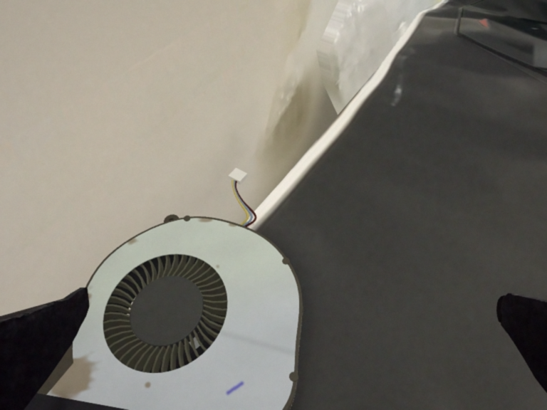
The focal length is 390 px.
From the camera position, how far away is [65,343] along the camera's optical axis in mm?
83

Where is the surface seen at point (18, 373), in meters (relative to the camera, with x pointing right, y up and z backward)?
(-0.044, -0.029, -0.067)

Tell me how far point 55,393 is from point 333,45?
0.730 feet

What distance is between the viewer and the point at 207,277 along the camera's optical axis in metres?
0.155

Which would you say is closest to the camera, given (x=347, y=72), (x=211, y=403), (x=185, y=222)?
(x=211, y=403)

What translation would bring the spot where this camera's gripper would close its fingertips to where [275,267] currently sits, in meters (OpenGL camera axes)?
(-0.002, -0.002, -0.050)

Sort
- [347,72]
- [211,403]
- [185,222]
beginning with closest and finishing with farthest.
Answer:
[211,403] → [185,222] → [347,72]

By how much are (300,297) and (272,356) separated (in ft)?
0.077

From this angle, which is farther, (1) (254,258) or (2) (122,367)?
(1) (254,258)

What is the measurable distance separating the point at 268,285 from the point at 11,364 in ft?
0.301

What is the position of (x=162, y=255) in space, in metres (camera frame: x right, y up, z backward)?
(-0.046, -0.021, -0.164)

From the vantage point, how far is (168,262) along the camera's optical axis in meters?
0.157

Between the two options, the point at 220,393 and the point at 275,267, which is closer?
the point at 220,393

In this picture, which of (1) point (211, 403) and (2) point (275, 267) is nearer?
(1) point (211, 403)

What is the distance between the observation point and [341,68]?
0.814ft

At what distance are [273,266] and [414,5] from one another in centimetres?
26.5

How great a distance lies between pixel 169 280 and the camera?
15.0cm

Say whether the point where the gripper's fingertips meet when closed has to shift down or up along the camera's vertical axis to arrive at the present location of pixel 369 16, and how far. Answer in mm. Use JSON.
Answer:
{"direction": "up", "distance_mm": 148}

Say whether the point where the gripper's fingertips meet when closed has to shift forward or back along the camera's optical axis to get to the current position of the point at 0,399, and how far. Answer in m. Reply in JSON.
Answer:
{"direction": "back", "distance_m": 0.038}

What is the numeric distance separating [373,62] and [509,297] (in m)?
0.225

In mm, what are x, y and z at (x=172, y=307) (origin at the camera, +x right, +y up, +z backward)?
(-37, -38, -144)

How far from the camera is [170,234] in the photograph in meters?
0.162

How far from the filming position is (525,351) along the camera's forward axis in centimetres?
7.7

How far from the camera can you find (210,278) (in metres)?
0.152

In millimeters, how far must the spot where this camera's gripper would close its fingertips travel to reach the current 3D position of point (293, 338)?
41

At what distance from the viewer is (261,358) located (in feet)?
0.429
